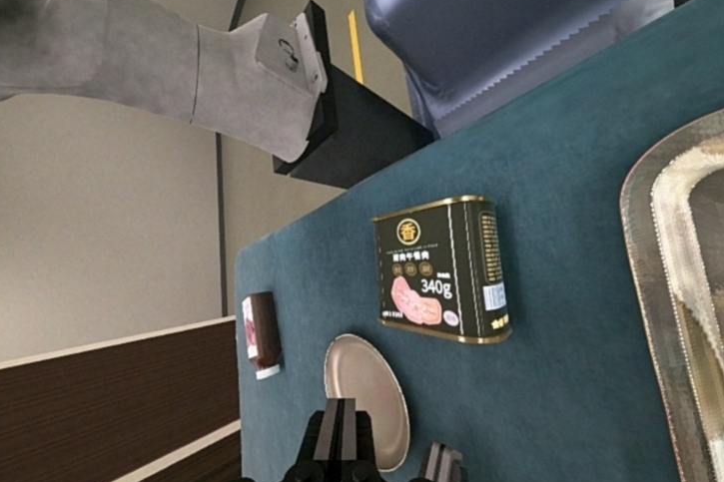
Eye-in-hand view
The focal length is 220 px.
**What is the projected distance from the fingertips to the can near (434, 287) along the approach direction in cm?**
About 4 cm along the axis.

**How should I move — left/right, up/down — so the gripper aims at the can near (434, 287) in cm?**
Correction is 6 cm to the right and 6 cm up.

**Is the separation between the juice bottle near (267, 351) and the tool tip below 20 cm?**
no

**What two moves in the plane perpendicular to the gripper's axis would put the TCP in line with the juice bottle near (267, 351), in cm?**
Aligning the claw with the juice bottle near (267, 351) in the gripper's own frame takes 16 cm to the left and 9 cm down.

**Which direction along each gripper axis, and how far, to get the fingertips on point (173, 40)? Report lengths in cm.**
The hand-frame displacement from the fingertips to point (173, 40) is 18 cm to the left, 30 cm up and 10 cm forward.

